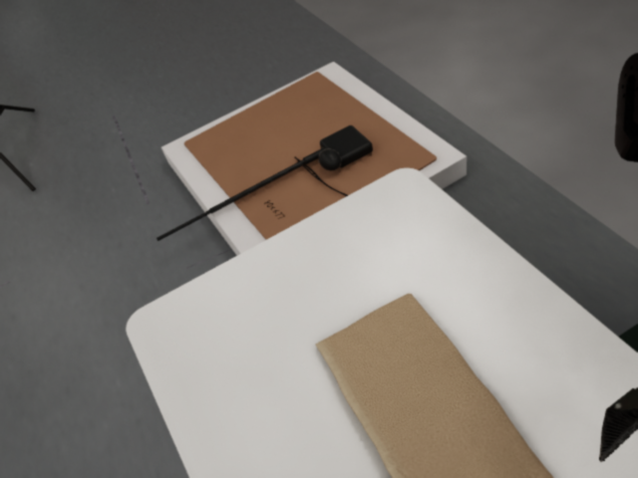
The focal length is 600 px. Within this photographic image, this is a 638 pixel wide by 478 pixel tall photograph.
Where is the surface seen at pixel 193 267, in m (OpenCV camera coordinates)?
(-0.447, 0.101, 2.128)

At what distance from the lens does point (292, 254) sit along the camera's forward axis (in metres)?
1.037

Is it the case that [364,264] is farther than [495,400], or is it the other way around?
[364,264]

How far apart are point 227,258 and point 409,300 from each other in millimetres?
1299

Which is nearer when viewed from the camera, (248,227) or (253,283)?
(253,283)

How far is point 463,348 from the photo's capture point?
0.864 m

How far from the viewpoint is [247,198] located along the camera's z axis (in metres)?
2.162

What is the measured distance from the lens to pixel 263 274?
1018 millimetres

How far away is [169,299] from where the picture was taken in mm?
1014

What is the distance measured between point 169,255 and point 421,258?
4.590 feet

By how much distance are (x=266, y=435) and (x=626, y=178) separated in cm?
174.0

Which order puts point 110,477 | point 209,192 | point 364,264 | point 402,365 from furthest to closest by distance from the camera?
point 209,192 > point 110,477 > point 364,264 > point 402,365

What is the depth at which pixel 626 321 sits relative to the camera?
5.584ft

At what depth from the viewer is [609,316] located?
1722 mm

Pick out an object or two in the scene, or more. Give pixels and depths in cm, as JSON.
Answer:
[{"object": "white box", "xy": [199, 179], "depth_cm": 229.3}, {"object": "long brown strip", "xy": [417, 401], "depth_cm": 80.0}]

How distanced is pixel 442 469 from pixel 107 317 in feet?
5.175

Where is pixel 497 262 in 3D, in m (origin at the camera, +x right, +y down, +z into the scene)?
(0.287, 0.038, 0.955)

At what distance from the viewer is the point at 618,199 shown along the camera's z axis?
1.999 metres
